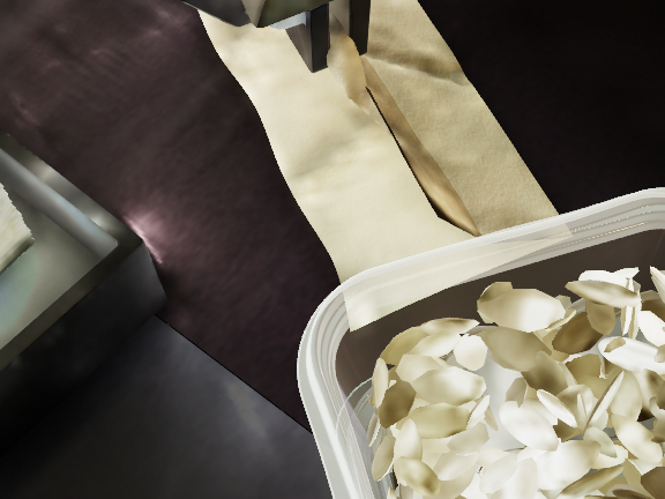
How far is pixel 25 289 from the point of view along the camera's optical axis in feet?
1.21

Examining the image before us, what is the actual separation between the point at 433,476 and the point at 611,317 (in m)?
0.07

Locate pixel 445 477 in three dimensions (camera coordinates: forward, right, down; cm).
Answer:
(29.2, 3.1, 6.2)

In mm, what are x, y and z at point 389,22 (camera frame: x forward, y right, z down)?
(417, 22, -88)

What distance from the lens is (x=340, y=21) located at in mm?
338

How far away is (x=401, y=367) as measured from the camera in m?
0.31

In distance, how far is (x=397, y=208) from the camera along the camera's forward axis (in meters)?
0.39

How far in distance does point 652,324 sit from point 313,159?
0.14 meters

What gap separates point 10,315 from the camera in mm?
362

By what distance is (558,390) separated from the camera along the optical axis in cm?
30.4

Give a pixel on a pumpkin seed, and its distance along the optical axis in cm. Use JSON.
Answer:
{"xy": [537, 430], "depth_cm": 29.4}

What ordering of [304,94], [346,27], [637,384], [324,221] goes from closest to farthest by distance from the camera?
[637,384]
[346,27]
[324,221]
[304,94]

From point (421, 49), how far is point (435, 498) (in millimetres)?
184

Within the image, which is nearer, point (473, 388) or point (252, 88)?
point (473, 388)

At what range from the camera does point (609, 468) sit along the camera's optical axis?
29.0 cm

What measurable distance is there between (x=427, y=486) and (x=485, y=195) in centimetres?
12.0

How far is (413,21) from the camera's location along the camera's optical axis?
425 mm

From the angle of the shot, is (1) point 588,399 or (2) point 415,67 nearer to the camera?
(1) point 588,399
